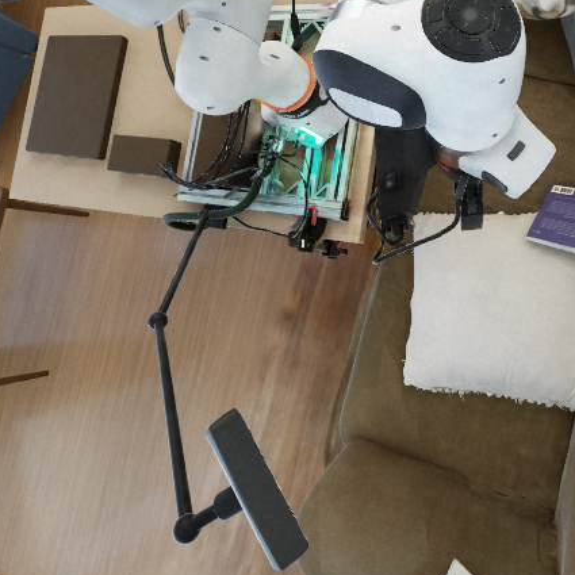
What's the camera's distance to the purple book at pixel (x=563, y=218) in millimetres? Number only.
895
Tell me the distance from the camera to pixel (x=555, y=79). Use millimetres. Number only.
983
dist the purple book at pixel (x=563, y=218) to pixel (x=249, y=89) in millimetres? Number only.
716
How far does the camera sit from pixel (x=302, y=482) in millimetres? Number only.
1953
is pixel (x=249, y=89) behind pixel (x=371, y=491) depth-wise
Answer yes or no.
No
Give the range difference of pixel (x=342, y=301) relative to pixel (x=528, y=200). Use millimetres. Number only.
813
